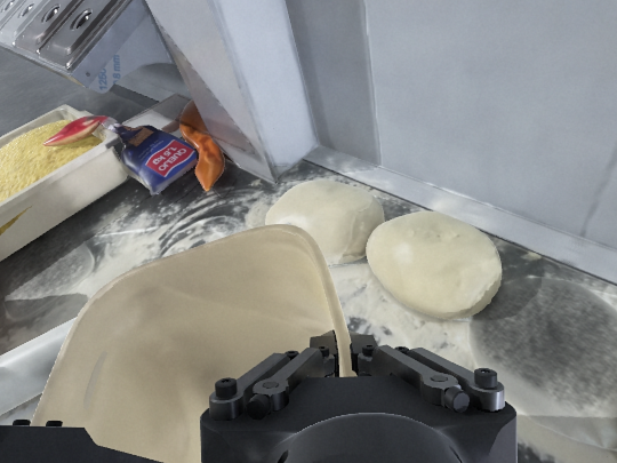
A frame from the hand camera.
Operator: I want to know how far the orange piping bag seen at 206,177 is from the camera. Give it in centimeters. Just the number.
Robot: 73.6
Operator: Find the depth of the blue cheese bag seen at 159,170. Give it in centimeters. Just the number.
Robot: 77.5
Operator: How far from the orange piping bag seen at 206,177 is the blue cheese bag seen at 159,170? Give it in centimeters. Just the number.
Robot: 11.2
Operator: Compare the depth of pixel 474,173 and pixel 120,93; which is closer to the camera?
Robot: pixel 474,173
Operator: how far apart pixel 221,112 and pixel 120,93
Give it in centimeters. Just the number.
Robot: 73.2
